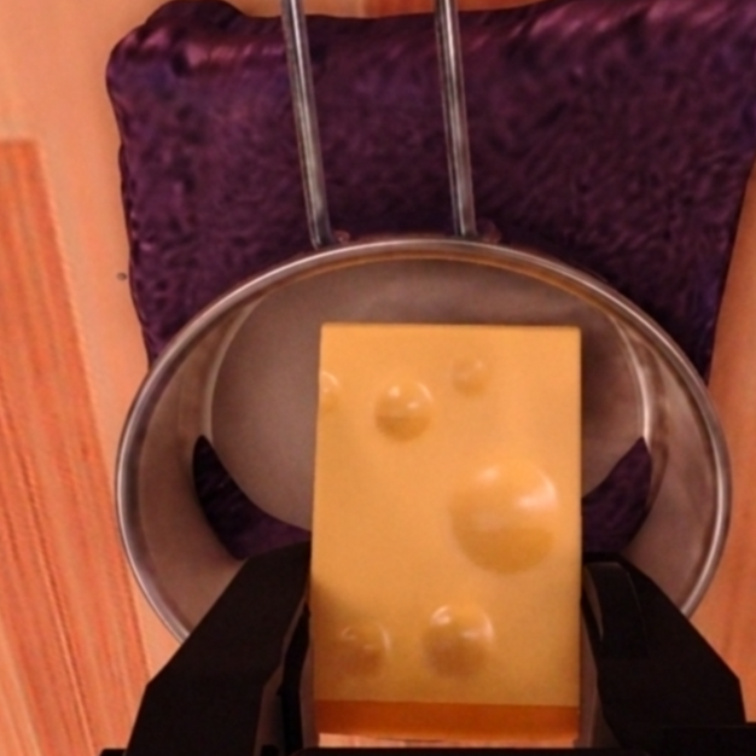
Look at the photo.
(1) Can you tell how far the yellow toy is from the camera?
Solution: roughly 5.1 inches
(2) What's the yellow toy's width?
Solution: roughly 1.5 inches
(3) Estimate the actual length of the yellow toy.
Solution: roughly 2.3 inches
